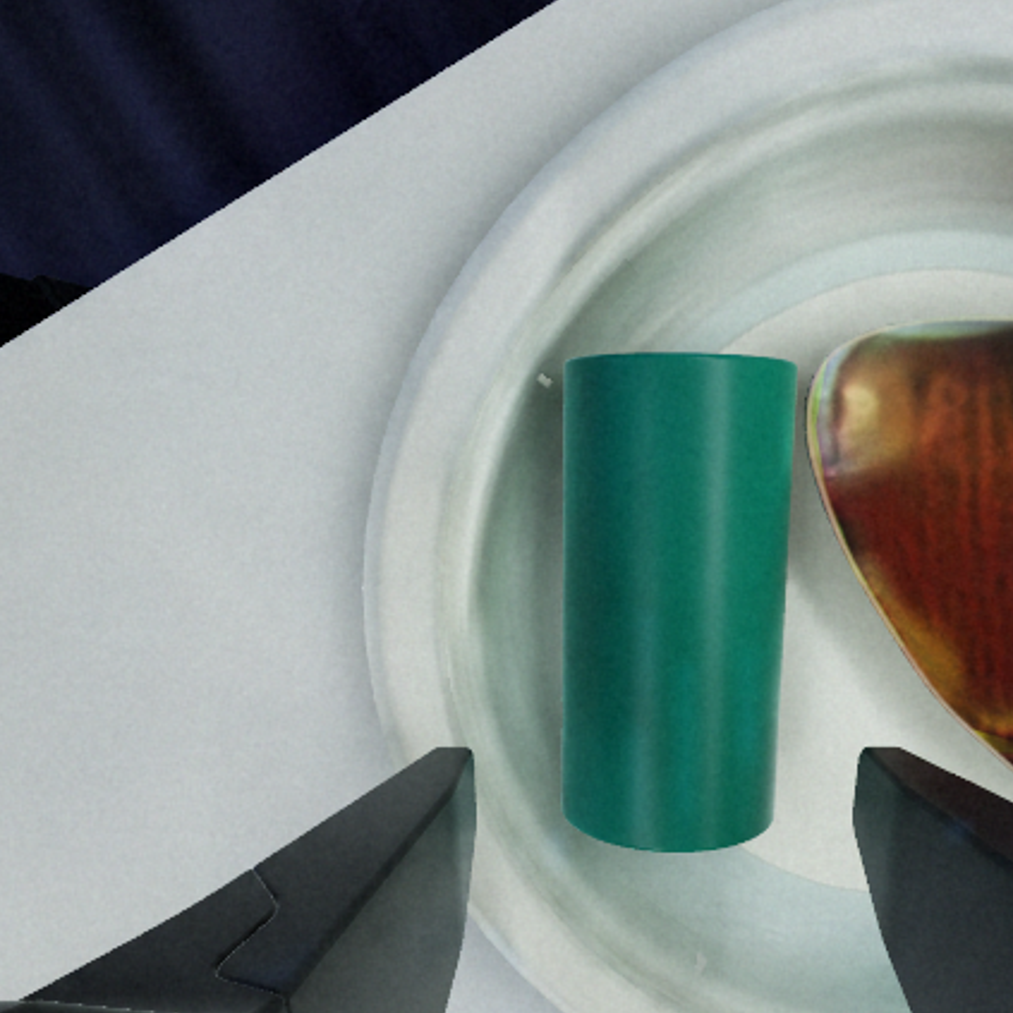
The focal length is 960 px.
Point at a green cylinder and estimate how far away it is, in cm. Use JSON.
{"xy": [635, 451], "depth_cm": 11.0}
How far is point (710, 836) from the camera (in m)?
0.12
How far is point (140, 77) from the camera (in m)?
0.83
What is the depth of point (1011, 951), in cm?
7.5
